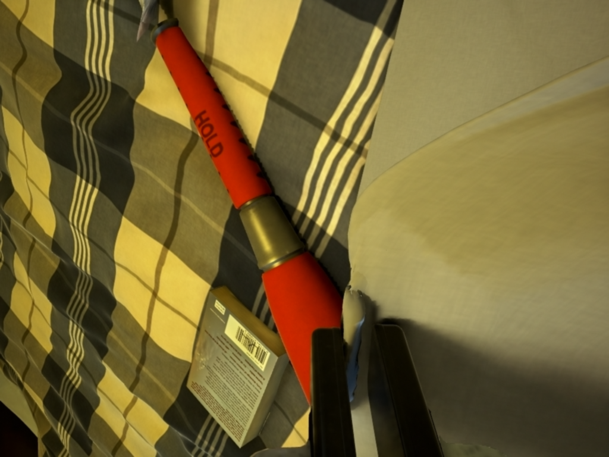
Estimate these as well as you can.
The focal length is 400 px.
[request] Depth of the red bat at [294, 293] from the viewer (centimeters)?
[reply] Its depth is about 31.7 cm.
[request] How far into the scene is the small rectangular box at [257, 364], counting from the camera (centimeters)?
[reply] The small rectangular box at [257, 364] sits about 40.3 cm away.
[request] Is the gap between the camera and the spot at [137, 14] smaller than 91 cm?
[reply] yes
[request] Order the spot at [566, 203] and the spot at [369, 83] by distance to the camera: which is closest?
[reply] Looks like the spot at [566, 203].
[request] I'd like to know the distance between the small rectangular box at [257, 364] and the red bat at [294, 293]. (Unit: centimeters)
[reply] Just about 12.8 cm.
